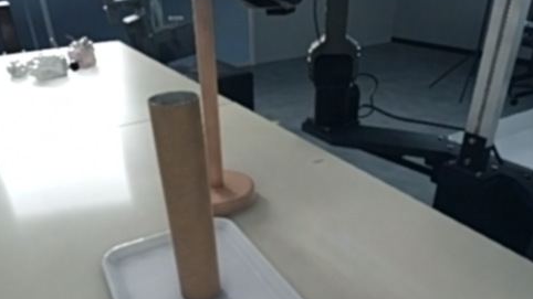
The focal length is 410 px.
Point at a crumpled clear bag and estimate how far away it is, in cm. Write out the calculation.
Pixel: (56, 64)
Edge pixels: (7, 73), (67, 61)
Span in the image = √((67 − 7)² + (73 − 61)²) = 61 px
Real span ≈ 22.5 cm
Distance from the camera = focal length × real span / span in the image = 410 × 22.5 / 61 = 151.2 cm
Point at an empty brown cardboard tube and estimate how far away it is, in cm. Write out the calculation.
Pixel: (178, 148)
Edge pixels: (164, 199), (211, 194)
Span in the image = √((211 − 164)² + (199 − 194)²) = 47 px
Real span ≈ 4.9 cm
Distance from the camera = focal length × real span / span in the image = 410 × 4.9 / 47 = 42.7 cm
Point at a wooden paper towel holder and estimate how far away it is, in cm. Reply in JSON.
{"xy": [238, 193], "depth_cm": 68.2}
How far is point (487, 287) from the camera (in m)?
0.503
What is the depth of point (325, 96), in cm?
84.8
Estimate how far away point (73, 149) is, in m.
0.930
